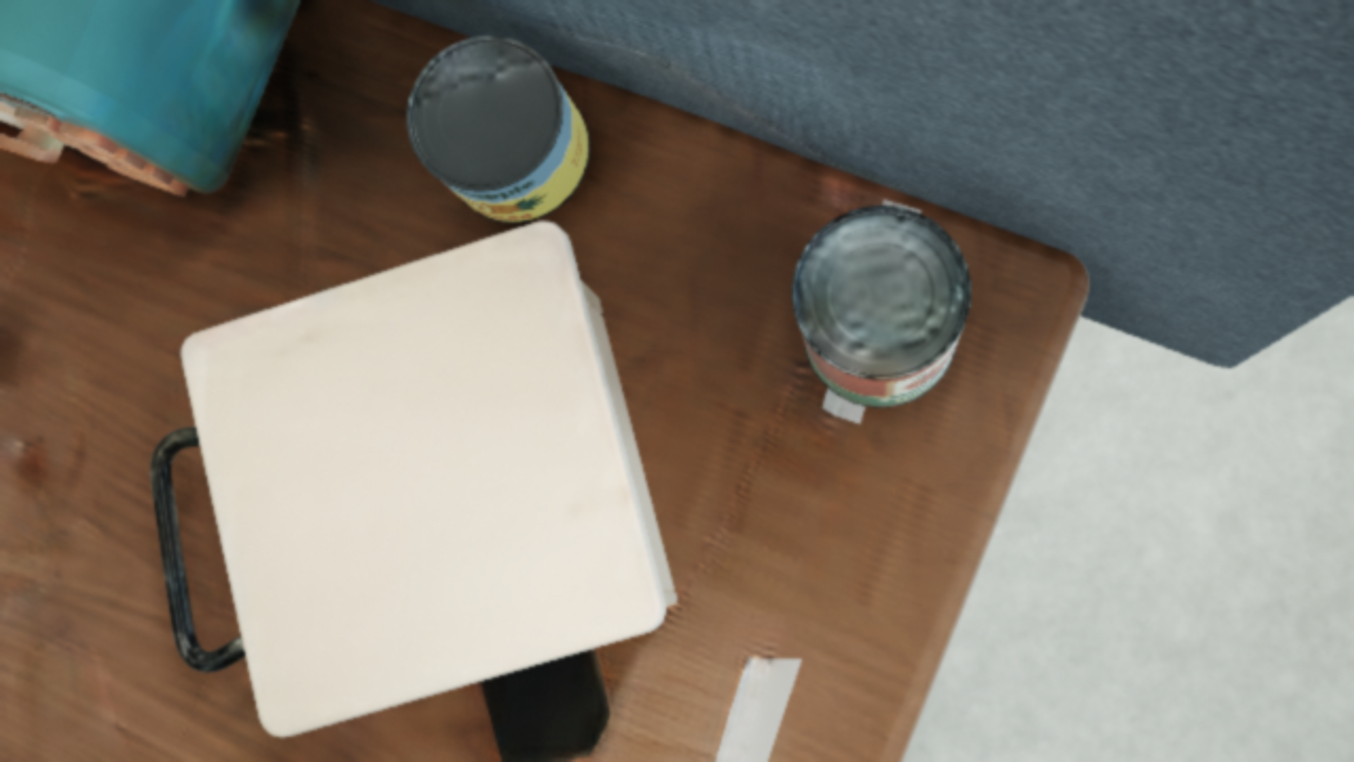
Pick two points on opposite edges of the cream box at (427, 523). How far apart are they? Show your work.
True span ~ 15.2 cm
Edges: (228, 576), (642, 468)
Apparent span = sqrt((642 - 228)**2 + (576 - 468)**2) = 428 px
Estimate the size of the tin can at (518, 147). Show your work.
True span ~ 8.1 cm
Edges: (431, 60), (570, 198)
Apparent span = sqrt((570 - 431)**2 + (198 - 60)**2) = 196 px
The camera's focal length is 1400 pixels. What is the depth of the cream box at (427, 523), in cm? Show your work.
Distance from the camera = focal length * true span / apparent span = 1400 * 15.2 / 428 = 49.7 cm
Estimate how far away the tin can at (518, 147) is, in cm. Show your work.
Distance from the camera = focal length * true span / apparent span = 1400 * 8.1 / 196 = 57.9 cm
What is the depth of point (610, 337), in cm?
58.9
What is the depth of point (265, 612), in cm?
49.0
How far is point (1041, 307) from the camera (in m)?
0.564
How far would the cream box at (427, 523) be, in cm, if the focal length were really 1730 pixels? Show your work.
Distance from the camera = focal length * true span / apparent span = 1730 * 15.2 / 428 = 61.4 cm
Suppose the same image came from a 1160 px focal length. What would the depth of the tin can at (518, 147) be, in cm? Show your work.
Distance from the camera = focal length * true span / apparent span = 1160 * 8.1 / 196 = 47.9 cm
